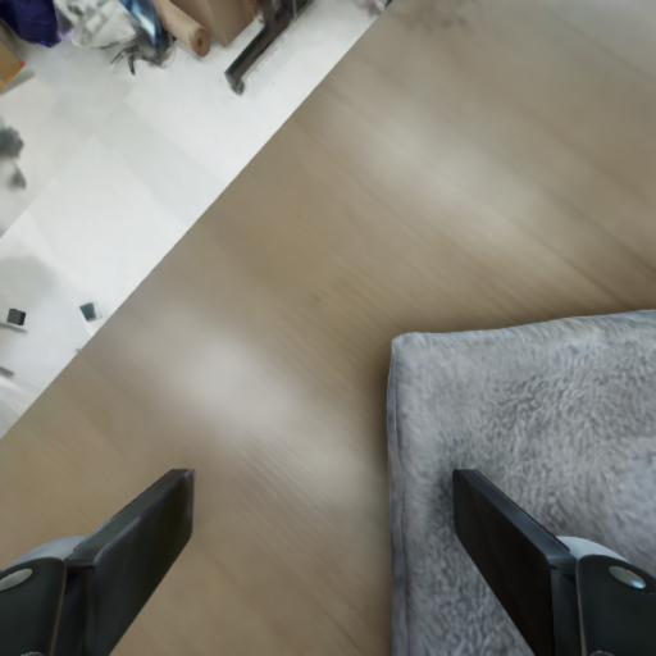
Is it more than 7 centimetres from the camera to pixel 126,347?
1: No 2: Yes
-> 2
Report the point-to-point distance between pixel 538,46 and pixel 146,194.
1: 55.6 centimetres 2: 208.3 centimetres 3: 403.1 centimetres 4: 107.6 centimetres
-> 4
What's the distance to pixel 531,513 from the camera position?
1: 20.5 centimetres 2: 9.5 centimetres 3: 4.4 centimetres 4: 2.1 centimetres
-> 2
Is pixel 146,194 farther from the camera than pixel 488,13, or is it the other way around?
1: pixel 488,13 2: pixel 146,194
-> 2
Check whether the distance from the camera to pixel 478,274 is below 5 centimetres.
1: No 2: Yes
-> 1
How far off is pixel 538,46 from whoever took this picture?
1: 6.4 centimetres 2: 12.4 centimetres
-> 2
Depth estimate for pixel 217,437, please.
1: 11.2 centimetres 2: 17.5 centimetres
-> 1
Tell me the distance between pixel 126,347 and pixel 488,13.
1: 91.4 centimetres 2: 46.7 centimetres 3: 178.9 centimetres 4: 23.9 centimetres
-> 4
